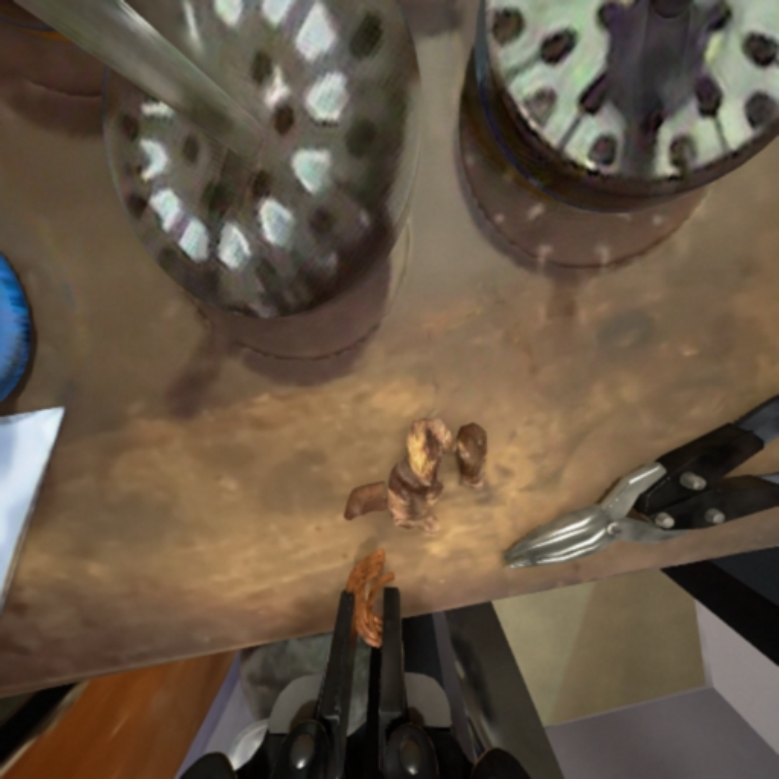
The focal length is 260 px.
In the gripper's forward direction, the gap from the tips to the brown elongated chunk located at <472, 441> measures 6.6cm.
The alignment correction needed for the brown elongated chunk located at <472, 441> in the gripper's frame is 5.9cm right and 4.4cm up.
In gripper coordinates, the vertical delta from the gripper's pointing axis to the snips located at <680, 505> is 0.5cm up.
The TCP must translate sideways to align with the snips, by 18.8cm right.
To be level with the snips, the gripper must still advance 5.9cm.
